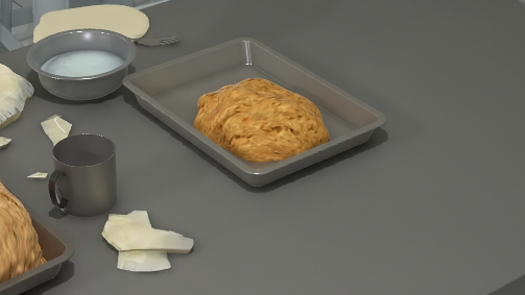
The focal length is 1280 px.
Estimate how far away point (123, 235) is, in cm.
181.5
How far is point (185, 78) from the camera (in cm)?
222.2
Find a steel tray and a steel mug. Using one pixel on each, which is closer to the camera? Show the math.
Steel tray: pixel (205, 75), depth ~ 224.4 cm
Steel mug: pixel (91, 195), depth ~ 185.8 cm
Comparison: 185.8 < 224.4
Closer: steel mug
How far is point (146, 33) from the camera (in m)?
2.402
